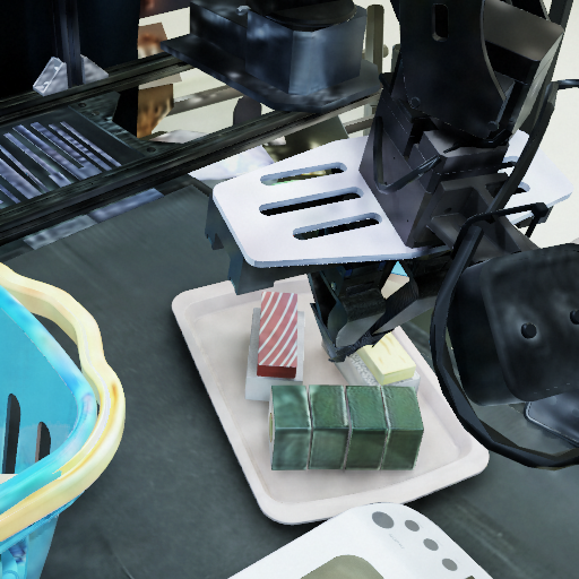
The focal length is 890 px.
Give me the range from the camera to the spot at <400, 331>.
630 mm
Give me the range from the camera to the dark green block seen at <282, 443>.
518 mm
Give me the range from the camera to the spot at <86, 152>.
821 mm
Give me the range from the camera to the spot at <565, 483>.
546 mm
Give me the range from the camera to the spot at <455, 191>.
306 mm
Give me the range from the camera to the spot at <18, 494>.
352 mm
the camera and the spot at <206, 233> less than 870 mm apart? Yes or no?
Yes
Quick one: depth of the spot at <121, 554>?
483 mm
